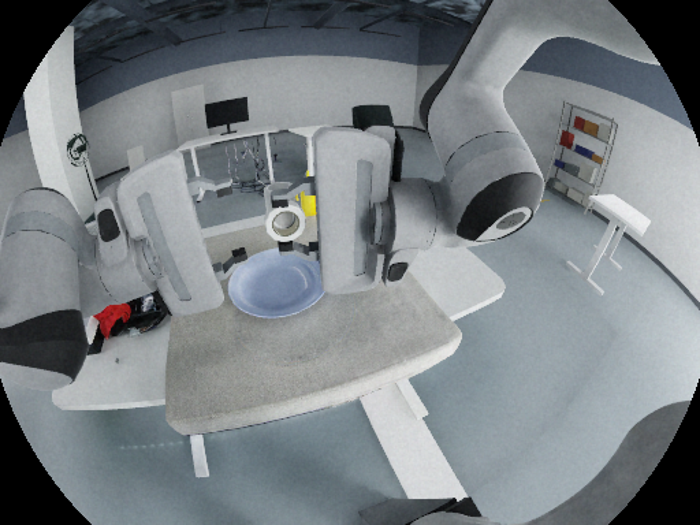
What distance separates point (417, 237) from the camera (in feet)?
0.849

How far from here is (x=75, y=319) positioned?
0.110 meters

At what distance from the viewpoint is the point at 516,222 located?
0.205 meters

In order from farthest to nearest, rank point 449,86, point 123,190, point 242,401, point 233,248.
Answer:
point 233,248
point 242,401
point 449,86
point 123,190

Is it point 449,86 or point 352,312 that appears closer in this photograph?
point 449,86

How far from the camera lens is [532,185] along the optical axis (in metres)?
0.169

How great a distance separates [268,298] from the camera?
0.459 m

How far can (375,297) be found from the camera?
47.6cm

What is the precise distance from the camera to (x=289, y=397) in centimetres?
31.5

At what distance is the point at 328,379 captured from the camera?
1.118ft

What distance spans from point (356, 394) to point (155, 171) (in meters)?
0.388

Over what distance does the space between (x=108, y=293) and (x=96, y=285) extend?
0.66 inches

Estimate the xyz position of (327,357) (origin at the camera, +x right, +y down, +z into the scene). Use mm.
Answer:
(-35, 146, 371)

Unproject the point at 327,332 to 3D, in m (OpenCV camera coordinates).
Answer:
(-0.037, 0.117, 0.408)

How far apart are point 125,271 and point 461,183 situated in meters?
0.332

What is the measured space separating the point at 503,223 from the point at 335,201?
16.5 cm

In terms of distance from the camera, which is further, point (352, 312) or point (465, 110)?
point (352, 312)
